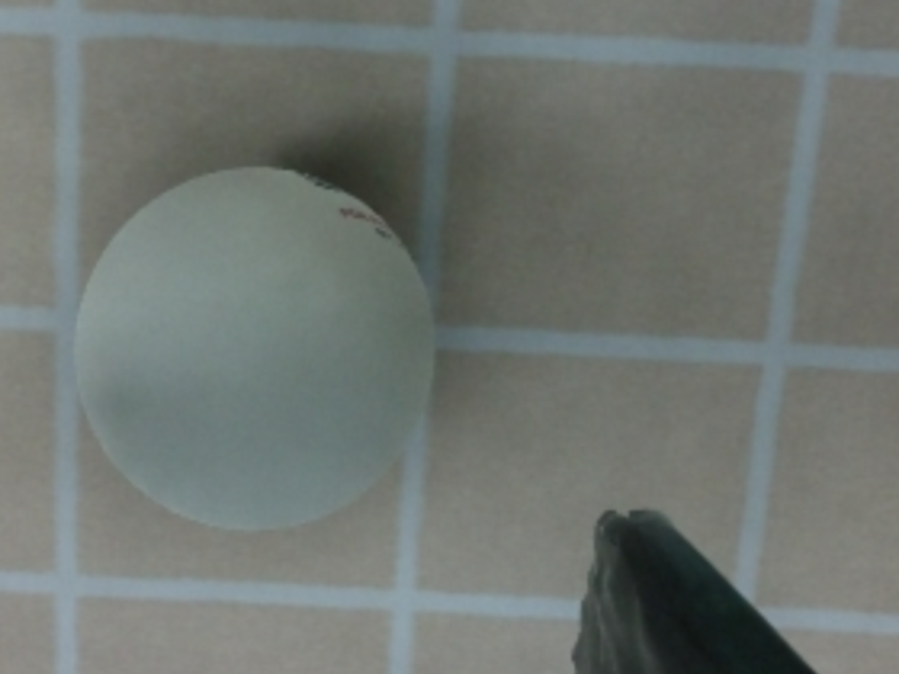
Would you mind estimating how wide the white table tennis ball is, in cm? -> 3.7 centimetres
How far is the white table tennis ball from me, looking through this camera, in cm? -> 9.2 centimetres
